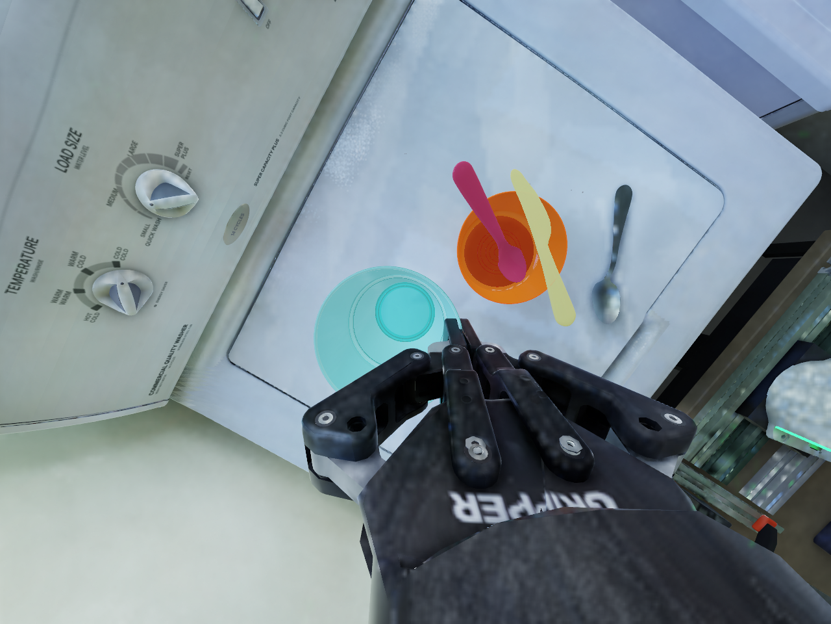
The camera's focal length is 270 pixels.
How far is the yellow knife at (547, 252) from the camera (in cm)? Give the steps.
Real size ≈ 16.7 cm
Edge pixels: (522, 174), (570, 324)
Apparent size = √((570 - 522)² + (324 - 174)²) = 157 px
Depth = focal length · real size / apparent size = 270 · 16.7 / 157 = 28.7 cm
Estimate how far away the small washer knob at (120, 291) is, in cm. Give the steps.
Real size ≈ 3.7 cm
Edge pixels: (112, 308), (131, 270)
Apparent size = √((131 - 112)² + (308 - 270)²) = 42 px
Depth = focal length · real size / apparent size = 270 · 3.7 / 42 = 23.8 cm
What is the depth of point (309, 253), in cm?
34.1
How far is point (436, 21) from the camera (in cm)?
30.2
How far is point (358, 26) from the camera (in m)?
0.30
